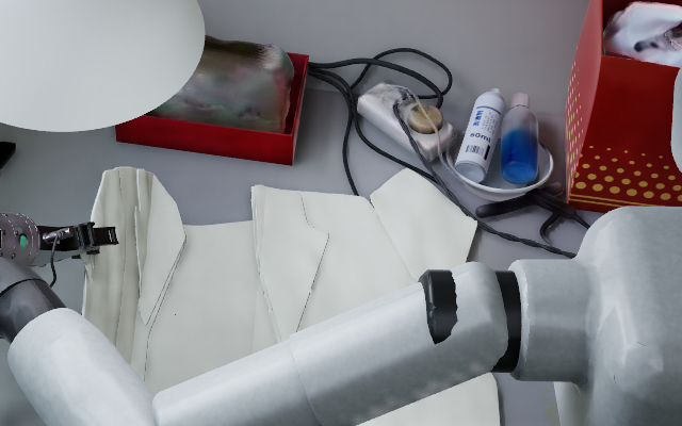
depth at the dark twisted cord at (554,249)	8 feet
distance camera to the cable at (438,142)	8 feet
measured distance the white bottle at (468,159) to the red tray box at (236,146)	1 foot
the white bottle at (468,159) depth estimate	8 feet
Euclidean pixel (226,63)–pixel (359,296)	1 foot
camera range to pixel (346,281)	8 feet
viewer distance to pixel (169,144)	8 feet
the blue bottle at (523,147) z distance from camera	8 feet
